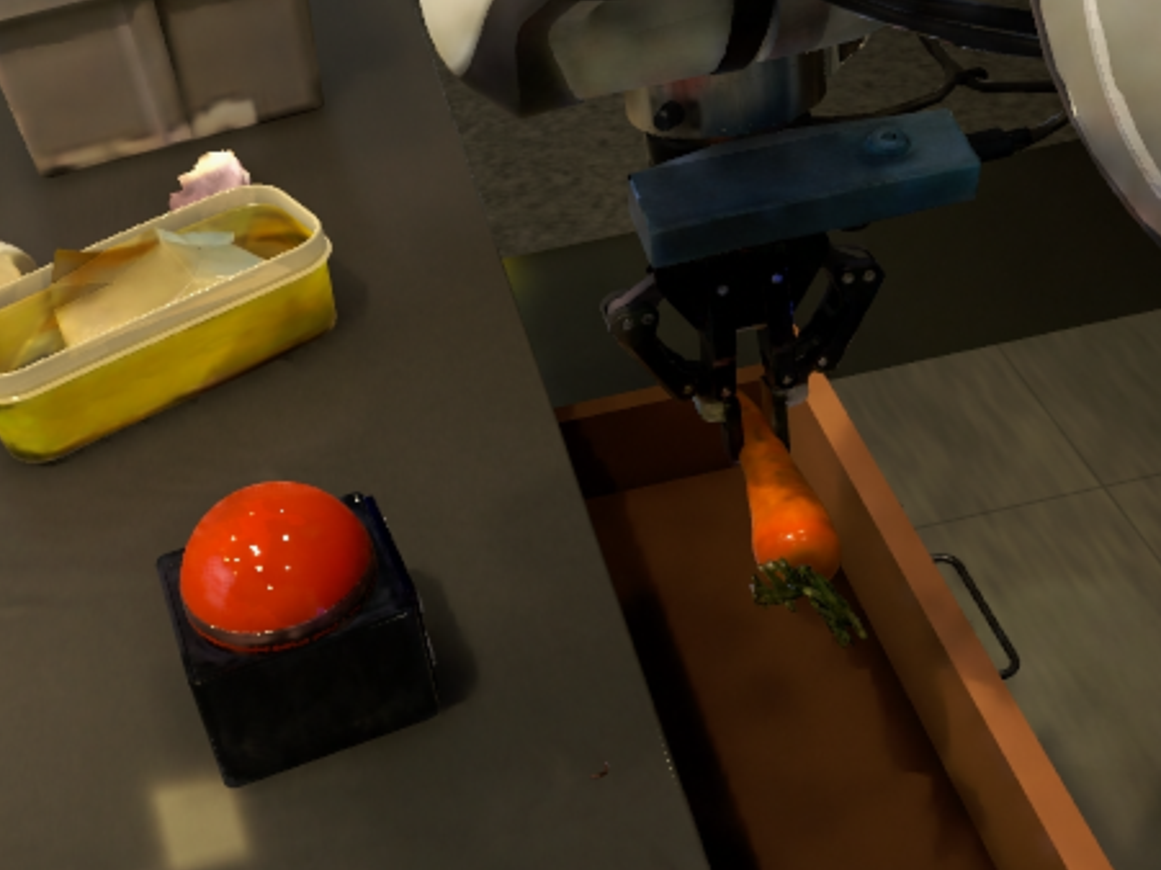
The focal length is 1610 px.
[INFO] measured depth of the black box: 28.5 inches.
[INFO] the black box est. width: 4.3 inches.
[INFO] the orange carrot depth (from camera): 28.2 inches.
